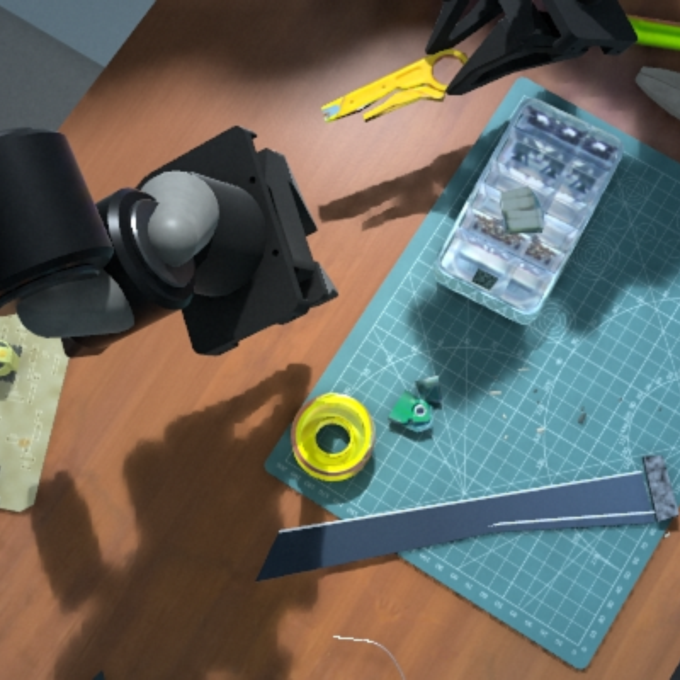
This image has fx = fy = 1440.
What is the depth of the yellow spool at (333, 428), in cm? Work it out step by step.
Actual size ~ 5.3 cm
Edges: (333, 393), (333, 481)
Apparent size = 481 - 393 = 88 px
Depth = focal length * actual size / apparent size = 1440 * 5.3 / 88 = 86.7 cm
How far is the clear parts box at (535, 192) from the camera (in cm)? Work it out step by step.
Actual size ~ 13.3 cm
Edges: (478, 302), (576, 117)
Apparent size = sqrt((576 - 478)**2 + (302 - 117)**2) = 209 px
Depth = focal length * actual size / apparent size = 1440 * 13.3 / 209 = 91.6 cm
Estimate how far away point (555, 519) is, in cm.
84.0
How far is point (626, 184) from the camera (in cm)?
89.8
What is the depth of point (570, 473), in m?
0.85
